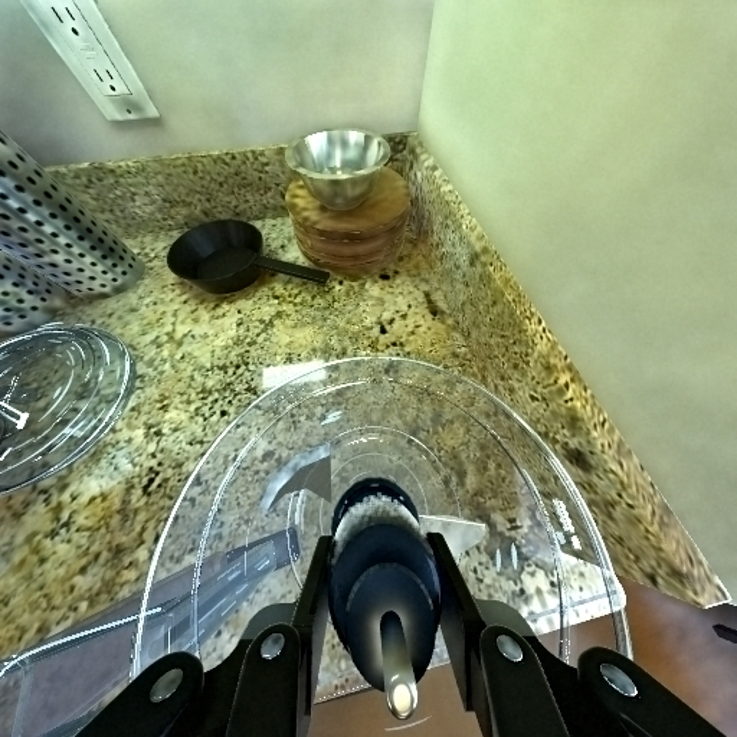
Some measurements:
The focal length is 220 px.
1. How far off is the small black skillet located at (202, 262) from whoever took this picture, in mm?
386 millimetres
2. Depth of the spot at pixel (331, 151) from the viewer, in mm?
326 millimetres
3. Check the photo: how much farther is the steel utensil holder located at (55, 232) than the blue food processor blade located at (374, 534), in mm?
211 millimetres
